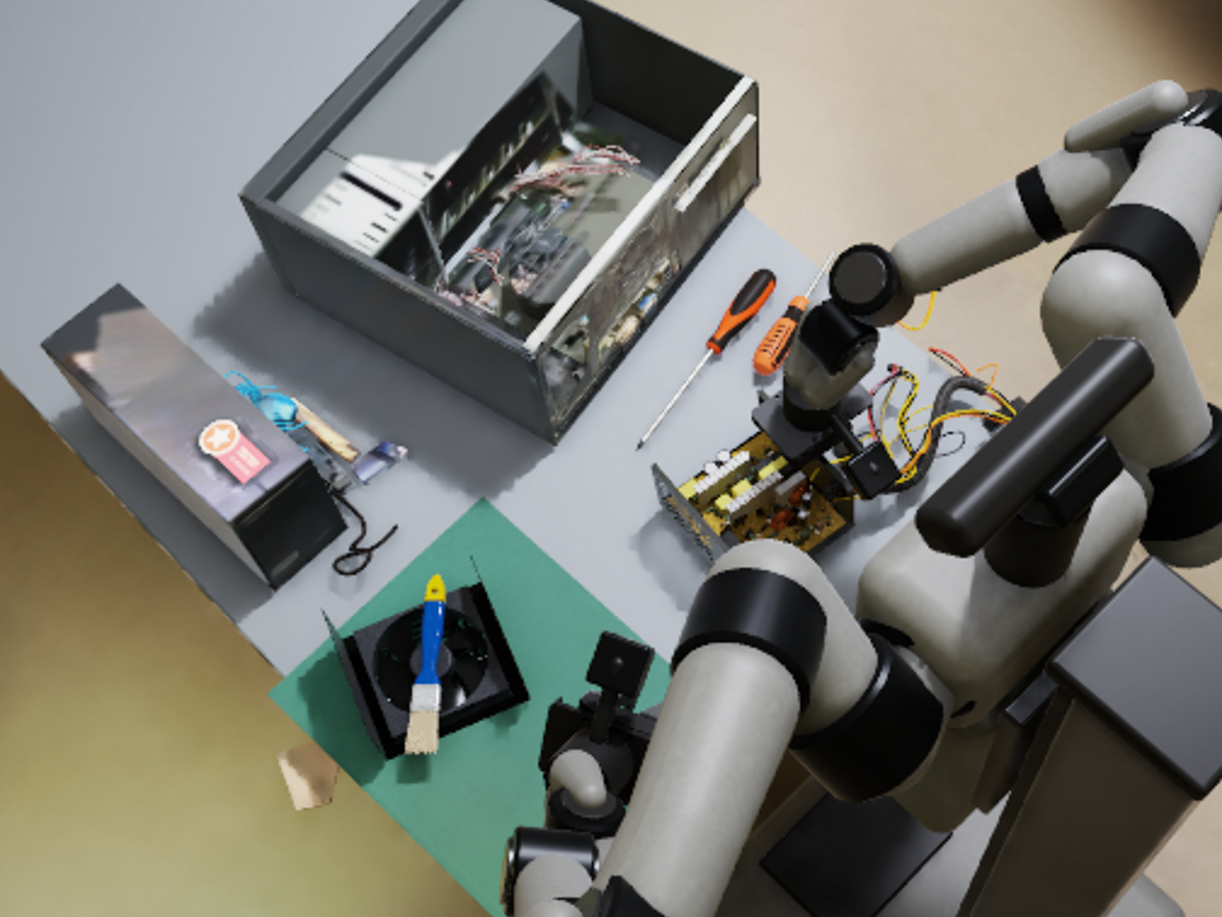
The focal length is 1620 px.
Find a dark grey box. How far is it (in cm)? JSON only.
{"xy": [120, 348], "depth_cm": 160.4}
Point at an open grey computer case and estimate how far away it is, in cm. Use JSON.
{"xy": [493, 188], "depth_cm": 179.7}
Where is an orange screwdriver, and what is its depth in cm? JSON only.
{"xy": [774, 345], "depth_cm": 173.7}
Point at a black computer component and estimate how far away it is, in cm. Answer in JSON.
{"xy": [483, 682], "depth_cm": 157.8}
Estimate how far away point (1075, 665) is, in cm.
103.2
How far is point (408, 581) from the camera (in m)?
1.657
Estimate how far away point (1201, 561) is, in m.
1.167
